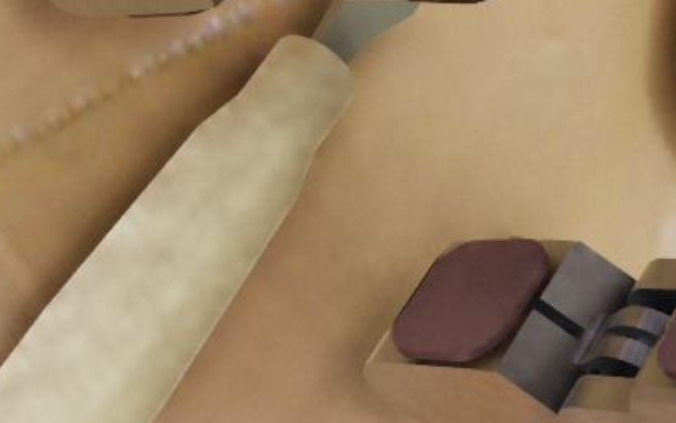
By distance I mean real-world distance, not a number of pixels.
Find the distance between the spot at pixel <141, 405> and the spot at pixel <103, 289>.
roughly 22 mm
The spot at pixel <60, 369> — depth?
roughly 276 mm
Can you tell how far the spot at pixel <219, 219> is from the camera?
roughly 296 mm
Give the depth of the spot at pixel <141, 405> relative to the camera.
roughly 282 mm
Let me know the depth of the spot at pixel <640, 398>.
roughly 274 mm
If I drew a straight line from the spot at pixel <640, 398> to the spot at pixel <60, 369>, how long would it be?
roughly 99 mm
